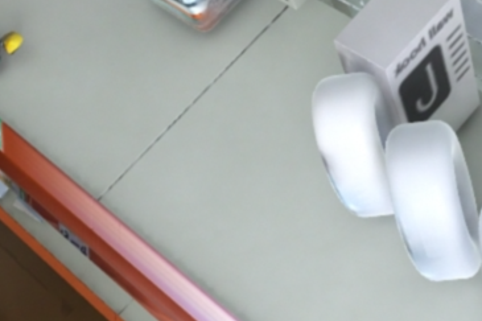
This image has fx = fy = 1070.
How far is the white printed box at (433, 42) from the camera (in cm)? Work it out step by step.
Actual size ≈ 9.5 cm
Opposite edges: (384, 96), (462, 12)
Apparent size = √((462 - 384)² + (96 - 12)²) = 115 px
Depth = focal length · actual size / apparent size = 1070 · 9.5 / 115 = 88.4 cm
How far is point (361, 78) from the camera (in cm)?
82.3
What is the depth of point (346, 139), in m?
0.81
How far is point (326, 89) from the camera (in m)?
0.82
